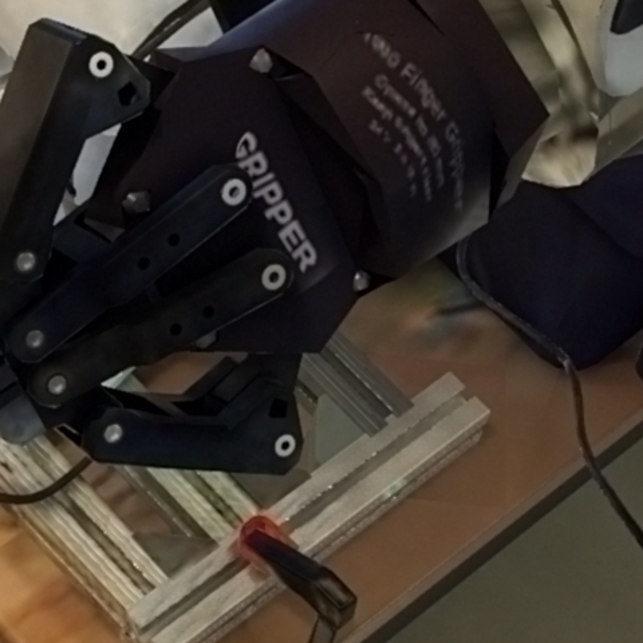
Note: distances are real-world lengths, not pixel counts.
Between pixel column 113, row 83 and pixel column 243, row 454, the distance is 100 mm.
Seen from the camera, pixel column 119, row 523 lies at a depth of 1356 mm.
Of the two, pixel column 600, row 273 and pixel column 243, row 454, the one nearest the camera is pixel column 243, row 454.
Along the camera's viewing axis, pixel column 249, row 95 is 534 mm out.
